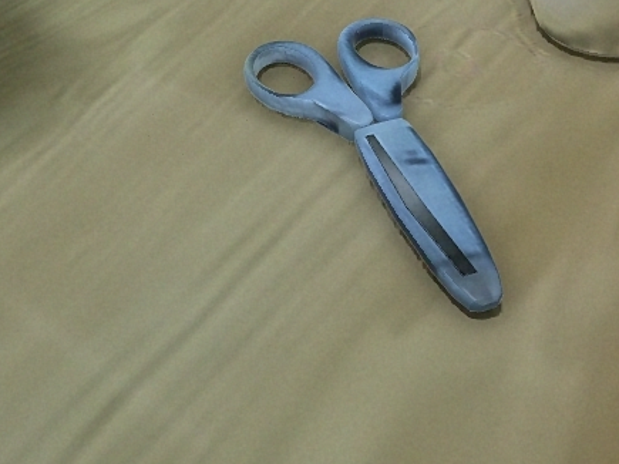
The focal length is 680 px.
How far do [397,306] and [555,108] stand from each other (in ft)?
0.33

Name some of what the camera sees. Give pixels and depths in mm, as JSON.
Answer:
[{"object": "light blue scissors", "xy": [332, 88], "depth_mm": 232}]

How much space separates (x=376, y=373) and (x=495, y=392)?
2.9 cm

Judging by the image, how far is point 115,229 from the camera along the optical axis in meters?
0.20

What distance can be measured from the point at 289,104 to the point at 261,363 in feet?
0.32

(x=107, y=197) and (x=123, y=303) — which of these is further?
(x=107, y=197)

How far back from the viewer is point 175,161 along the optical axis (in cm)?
22.4

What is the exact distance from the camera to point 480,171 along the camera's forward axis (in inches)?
8.45

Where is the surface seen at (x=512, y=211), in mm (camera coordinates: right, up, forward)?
(60, 6, 203)

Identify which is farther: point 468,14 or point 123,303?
point 468,14

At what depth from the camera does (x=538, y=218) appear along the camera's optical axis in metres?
0.20

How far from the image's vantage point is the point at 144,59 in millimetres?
264

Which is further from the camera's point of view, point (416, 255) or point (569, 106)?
point (569, 106)

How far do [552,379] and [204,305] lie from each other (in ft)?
0.30

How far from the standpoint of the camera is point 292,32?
0.27 m

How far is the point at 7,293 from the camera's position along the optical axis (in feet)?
0.62

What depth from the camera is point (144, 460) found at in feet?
0.51

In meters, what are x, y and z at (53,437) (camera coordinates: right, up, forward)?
(-0.061, -0.049, 0.160)
